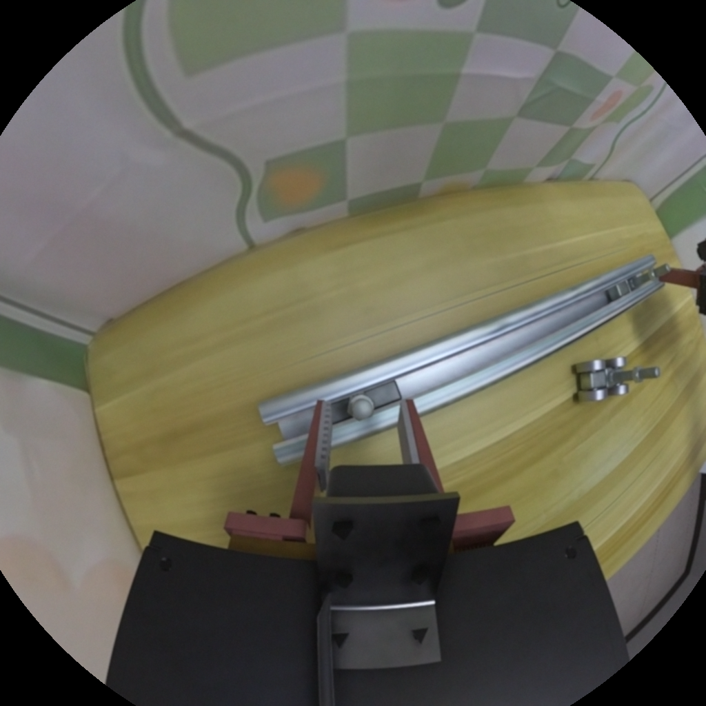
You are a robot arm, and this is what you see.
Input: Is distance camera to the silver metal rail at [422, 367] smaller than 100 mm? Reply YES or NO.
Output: NO.
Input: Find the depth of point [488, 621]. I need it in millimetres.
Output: It's roughly 43 mm from the lens.
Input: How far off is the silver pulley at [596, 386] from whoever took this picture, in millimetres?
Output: About 221 mm from the camera.
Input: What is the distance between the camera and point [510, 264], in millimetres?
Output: 264 mm from the camera.
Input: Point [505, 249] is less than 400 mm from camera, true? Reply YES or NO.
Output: YES.
